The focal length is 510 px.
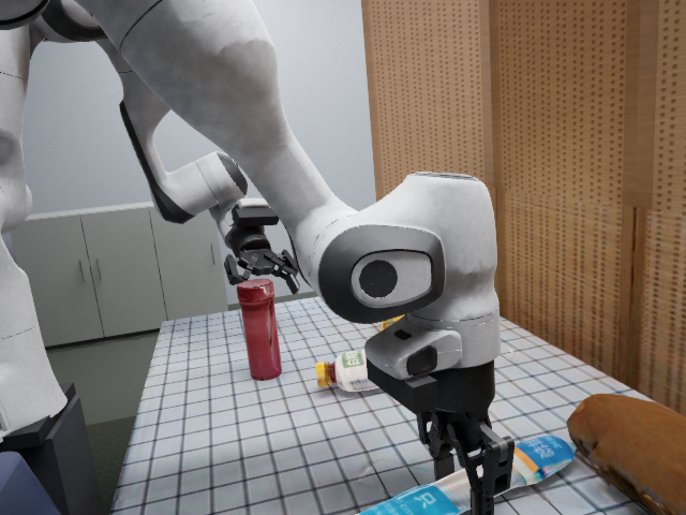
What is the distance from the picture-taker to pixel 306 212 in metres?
0.532

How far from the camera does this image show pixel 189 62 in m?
0.369

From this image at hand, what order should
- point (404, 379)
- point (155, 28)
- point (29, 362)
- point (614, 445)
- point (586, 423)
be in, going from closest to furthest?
point (155, 28)
point (404, 379)
point (614, 445)
point (586, 423)
point (29, 362)

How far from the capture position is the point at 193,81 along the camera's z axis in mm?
377

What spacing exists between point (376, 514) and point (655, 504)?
255 millimetres

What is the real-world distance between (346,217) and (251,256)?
0.573 meters

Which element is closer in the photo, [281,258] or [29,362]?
[29,362]

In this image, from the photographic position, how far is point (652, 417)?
20.12 inches

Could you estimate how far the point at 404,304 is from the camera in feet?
1.415

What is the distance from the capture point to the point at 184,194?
991 millimetres

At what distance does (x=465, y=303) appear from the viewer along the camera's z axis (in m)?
0.461

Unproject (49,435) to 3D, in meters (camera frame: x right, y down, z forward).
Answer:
(-0.442, 0.268, 0.773)

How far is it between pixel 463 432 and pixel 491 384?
0.056m

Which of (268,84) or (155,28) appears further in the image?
(268,84)

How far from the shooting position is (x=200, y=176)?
3.264 ft

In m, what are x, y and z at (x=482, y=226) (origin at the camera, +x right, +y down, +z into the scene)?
(0.124, -0.027, 0.453)

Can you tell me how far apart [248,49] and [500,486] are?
44.2 cm

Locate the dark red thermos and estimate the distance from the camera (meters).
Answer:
[264,312], 0.859 meters
